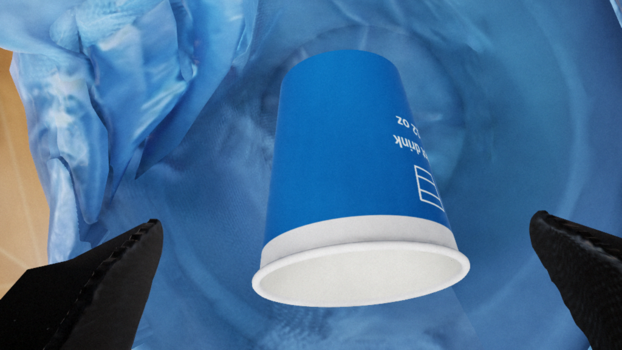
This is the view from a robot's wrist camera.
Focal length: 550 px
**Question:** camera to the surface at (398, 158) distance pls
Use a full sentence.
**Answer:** The z-distance from the camera to the surface at (398, 158) is 0.214 m.

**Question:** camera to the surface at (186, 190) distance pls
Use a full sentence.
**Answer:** The z-distance from the camera to the surface at (186, 190) is 0.290 m.

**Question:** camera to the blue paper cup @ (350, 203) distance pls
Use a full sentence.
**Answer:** The z-distance from the camera to the blue paper cup @ (350, 203) is 0.199 m.

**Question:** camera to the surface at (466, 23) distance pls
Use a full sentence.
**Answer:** The z-distance from the camera to the surface at (466, 23) is 0.318 m.

